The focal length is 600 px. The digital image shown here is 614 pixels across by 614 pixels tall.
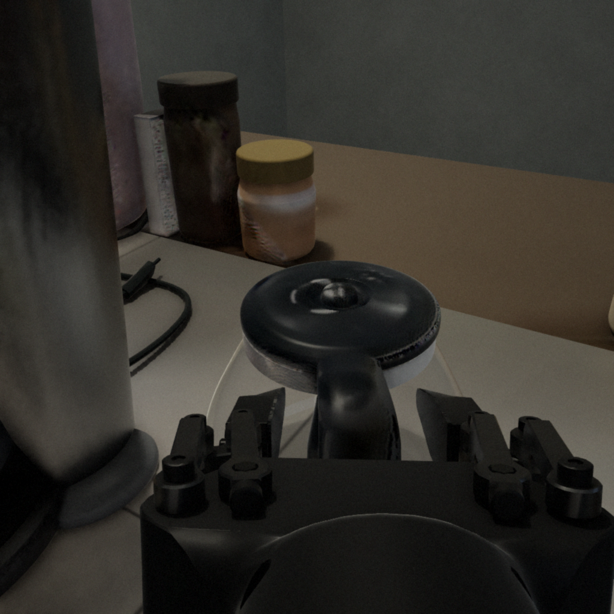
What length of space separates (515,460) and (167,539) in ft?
0.312

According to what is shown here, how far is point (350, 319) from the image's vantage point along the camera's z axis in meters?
0.267

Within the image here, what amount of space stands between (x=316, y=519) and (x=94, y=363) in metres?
0.231

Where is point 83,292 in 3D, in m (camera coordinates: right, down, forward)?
(-0.108, -0.007, 0.288)

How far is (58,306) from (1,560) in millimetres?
134

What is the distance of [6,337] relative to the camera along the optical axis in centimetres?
27.2

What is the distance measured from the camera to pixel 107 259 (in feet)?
0.990

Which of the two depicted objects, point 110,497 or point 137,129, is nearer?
point 110,497

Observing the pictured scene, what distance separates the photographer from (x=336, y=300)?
0.279 m

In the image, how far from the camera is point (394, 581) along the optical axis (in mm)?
73

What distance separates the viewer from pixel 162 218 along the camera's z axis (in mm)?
694

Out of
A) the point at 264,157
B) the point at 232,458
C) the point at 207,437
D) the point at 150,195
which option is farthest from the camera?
the point at 150,195

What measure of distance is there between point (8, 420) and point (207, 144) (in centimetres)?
39.5

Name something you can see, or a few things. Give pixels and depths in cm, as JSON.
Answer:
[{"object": "yellow-lidded jar", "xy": [293, 207], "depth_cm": 60.4}, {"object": "black power cord", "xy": [141, 276], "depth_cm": 56.5}]

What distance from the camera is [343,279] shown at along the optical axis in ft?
0.982

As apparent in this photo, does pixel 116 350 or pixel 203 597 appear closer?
pixel 203 597

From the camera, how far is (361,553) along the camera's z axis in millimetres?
80

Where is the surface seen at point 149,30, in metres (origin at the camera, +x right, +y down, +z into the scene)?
(-0.482, -0.844, 1.819)
